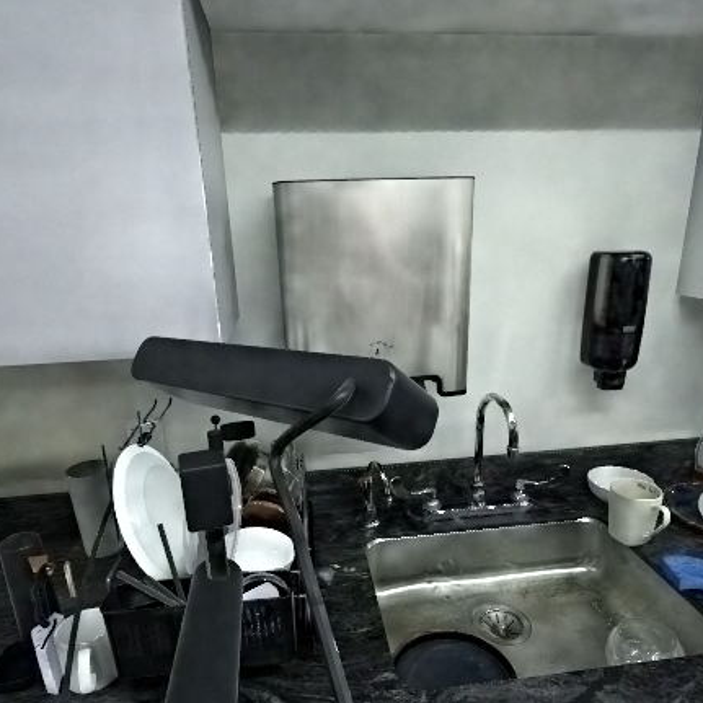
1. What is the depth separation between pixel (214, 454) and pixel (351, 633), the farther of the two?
about 0.557 m
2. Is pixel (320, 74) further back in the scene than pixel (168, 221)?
yes
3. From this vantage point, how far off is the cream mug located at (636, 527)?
about 0.983 m
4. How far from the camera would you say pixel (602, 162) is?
about 1.098 m
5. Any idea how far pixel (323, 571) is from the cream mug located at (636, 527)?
about 0.614 m
